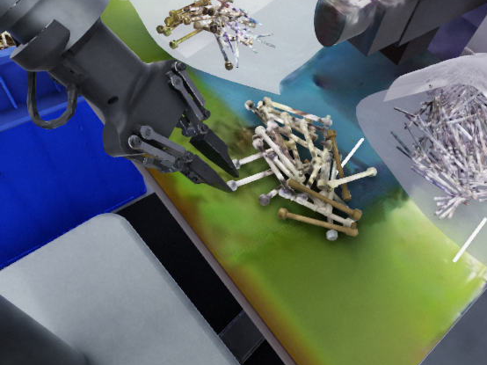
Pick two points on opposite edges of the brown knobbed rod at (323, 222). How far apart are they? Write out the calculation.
Actual size ≈ 8.2 cm
Edge pixels: (278, 211), (357, 230)
Size in the image = √((357 − 278)² + (230 − 211)²) = 81 px
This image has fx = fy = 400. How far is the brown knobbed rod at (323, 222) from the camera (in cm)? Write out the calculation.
Depth = focal length × actual size ÷ size in the image = 400 × 8.2 ÷ 81 = 40.5 cm
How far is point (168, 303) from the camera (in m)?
0.897
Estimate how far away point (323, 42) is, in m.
0.459
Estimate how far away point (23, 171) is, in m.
0.927
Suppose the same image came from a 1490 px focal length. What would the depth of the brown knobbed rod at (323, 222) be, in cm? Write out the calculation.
Depth = focal length × actual size ÷ size in the image = 1490 × 8.2 ÷ 81 = 150.8 cm
